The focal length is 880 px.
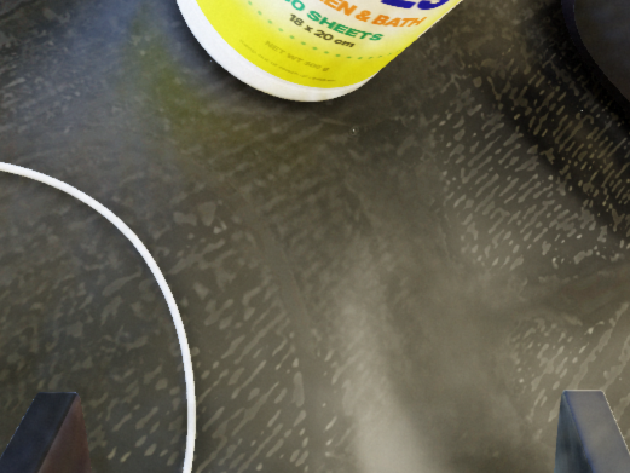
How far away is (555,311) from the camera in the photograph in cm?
42.0

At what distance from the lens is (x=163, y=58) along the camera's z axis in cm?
36.1

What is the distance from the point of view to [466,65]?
437 mm

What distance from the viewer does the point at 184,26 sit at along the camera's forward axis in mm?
370

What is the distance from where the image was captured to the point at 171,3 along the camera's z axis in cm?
37.0

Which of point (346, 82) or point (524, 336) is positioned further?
point (524, 336)

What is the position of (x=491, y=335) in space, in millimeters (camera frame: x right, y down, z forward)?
(80, 45, 399)

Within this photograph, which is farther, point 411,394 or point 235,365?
point 411,394

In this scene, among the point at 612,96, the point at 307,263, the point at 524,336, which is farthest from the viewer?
the point at 612,96

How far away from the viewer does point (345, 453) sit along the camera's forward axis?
0.350 meters

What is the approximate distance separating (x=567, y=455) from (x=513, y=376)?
0.831ft

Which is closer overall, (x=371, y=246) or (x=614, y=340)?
(x=371, y=246)

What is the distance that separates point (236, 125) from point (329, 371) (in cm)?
10.8

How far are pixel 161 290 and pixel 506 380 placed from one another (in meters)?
0.162

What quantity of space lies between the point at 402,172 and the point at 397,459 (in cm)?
12.7

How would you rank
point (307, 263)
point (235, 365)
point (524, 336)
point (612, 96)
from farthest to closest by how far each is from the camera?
point (612, 96) > point (524, 336) > point (307, 263) > point (235, 365)

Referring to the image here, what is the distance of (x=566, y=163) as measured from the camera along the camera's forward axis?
1.480ft

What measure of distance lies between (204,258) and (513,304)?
152 millimetres

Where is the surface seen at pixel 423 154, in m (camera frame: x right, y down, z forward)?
(0.051, -0.038, 0.410)

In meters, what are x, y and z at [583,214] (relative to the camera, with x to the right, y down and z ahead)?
(0.138, -0.011, 0.447)

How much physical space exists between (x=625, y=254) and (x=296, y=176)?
0.623 feet

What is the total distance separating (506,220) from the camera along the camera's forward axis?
422 mm

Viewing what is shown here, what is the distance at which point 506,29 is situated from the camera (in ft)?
1.502
